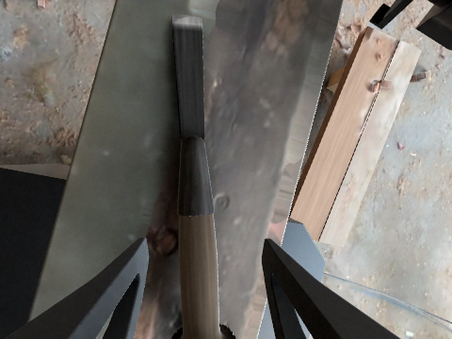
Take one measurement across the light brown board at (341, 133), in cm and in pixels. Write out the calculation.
True size ≈ 10.3 cm
Opposite edges: (321, 125), (358, 140)
Size in the image = √((358 - 321)² + (140 - 125)²) = 40 px
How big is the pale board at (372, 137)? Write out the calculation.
True size ≈ 55.8 cm
Opposite edges: (330, 244), (410, 45)
Size in the image = √((410 - 330)² + (244 - 45)²) = 214 px
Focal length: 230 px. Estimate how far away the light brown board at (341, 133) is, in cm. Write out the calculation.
Depth = focal length · true size / size in the image = 230 · 10.3 / 40 = 59.2 cm
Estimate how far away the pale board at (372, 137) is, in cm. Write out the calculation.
Depth = focal length · true size / size in the image = 230 · 55.8 / 214 = 60.0 cm
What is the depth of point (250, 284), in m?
0.186
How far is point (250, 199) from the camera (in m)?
0.183
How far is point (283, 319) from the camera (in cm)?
8.4
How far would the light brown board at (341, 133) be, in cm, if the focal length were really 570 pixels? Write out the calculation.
Depth = focal length · true size / size in the image = 570 · 10.3 / 40 = 146.8 cm
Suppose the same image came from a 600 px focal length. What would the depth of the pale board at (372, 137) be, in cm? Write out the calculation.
Depth = focal length · true size / size in the image = 600 · 55.8 / 214 = 156.4 cm
